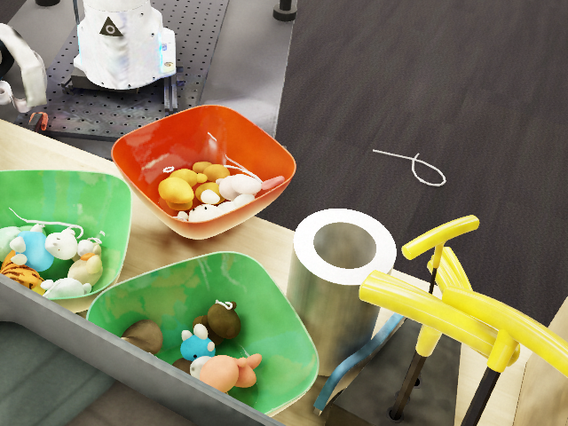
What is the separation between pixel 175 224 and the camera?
2.441ft

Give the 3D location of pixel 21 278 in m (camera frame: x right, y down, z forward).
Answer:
(-0.287, 0.071, 0.706)

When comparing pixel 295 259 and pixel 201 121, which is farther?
pixel 201 121

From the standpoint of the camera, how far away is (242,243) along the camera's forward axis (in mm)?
829

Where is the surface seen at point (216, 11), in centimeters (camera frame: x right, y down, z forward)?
(-15.2, -45.9, 146.8)

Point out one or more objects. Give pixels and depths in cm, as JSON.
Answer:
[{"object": "toy", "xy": [35, 249], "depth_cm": 72.2}, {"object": "hex key", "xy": [506, 344], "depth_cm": 47.7}, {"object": "coral plush rabbit", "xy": [213, 371], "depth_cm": 62.7}]

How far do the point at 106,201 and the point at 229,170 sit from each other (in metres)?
0.187

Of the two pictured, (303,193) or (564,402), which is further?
(303,193)

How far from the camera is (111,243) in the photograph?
2.555 feet

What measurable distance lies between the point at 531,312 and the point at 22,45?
1.556 meters

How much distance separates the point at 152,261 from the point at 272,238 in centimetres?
15.7

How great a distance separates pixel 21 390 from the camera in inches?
14.74

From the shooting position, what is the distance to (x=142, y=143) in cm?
85.4

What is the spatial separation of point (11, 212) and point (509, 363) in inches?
23.37

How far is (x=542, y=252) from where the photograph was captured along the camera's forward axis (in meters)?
2.106

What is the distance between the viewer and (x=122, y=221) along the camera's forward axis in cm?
77.1

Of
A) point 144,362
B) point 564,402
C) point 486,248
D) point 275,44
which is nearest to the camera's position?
point 144,362

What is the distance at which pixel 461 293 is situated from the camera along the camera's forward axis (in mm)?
513
